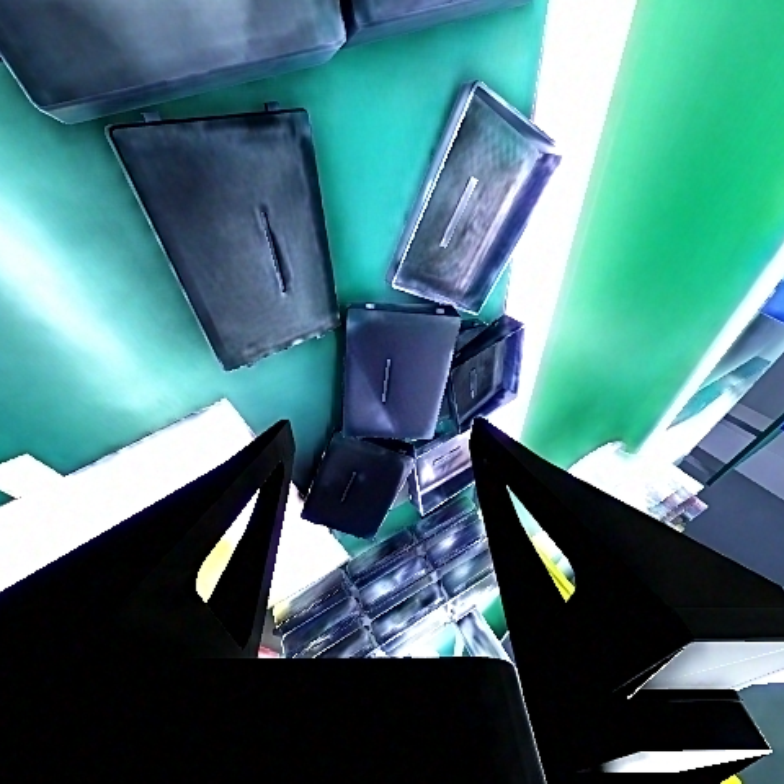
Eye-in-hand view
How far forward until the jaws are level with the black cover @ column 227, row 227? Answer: 3.0 cm.
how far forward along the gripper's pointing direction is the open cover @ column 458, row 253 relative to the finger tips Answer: 8.9 cm.
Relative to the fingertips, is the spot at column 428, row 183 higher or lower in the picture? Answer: Higher.
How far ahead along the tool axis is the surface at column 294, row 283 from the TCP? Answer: 4.3 cm.
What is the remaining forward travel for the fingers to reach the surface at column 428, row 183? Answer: 7.2 cm.
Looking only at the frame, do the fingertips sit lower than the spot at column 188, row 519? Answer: No.
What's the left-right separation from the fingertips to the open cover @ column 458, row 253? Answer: Right by 4.0 cm.
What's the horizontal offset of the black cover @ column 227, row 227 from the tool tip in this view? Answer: Left by 5.0 cm.
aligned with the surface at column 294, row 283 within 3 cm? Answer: No.
